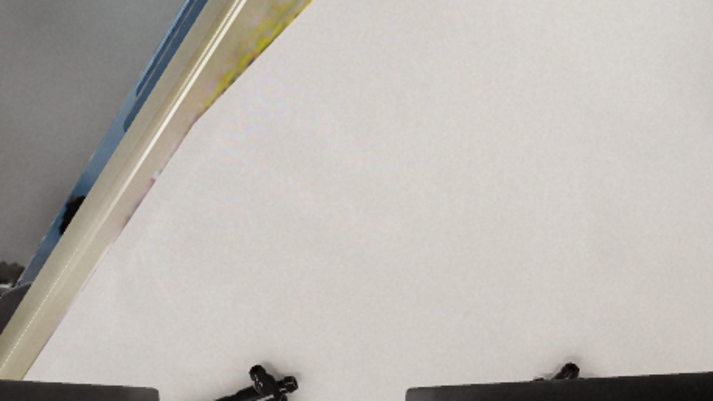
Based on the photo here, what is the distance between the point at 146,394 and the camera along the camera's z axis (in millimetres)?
77

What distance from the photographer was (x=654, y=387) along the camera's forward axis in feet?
0.113

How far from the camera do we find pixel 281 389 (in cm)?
28.9

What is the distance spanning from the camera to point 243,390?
29.2 centimetres

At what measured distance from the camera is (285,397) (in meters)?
0.292

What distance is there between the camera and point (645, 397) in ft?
0.116

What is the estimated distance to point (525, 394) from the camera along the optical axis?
0.049 m
